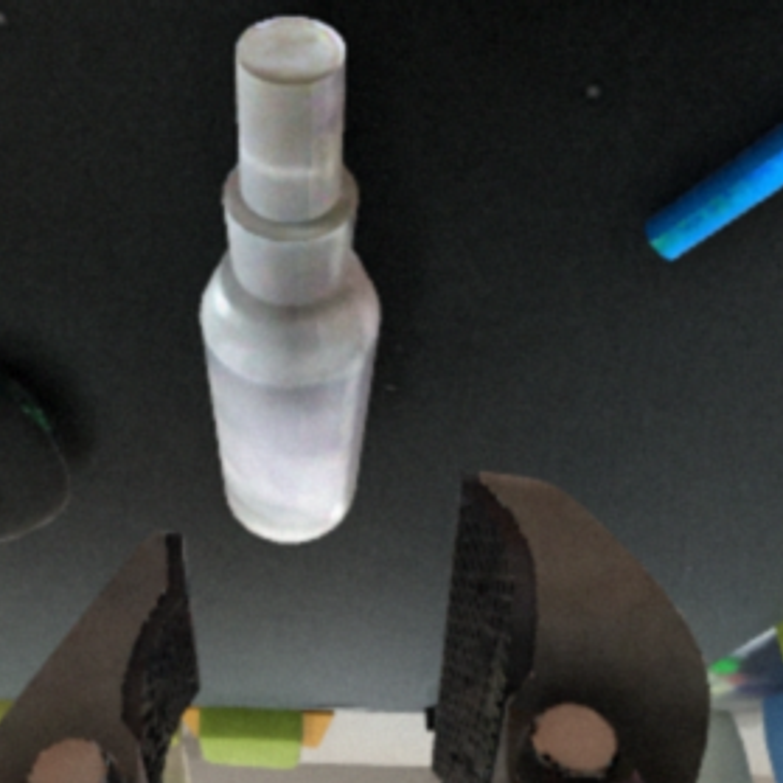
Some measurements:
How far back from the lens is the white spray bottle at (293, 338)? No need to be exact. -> That's 0.13 meters.
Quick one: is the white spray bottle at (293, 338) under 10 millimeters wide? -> No.
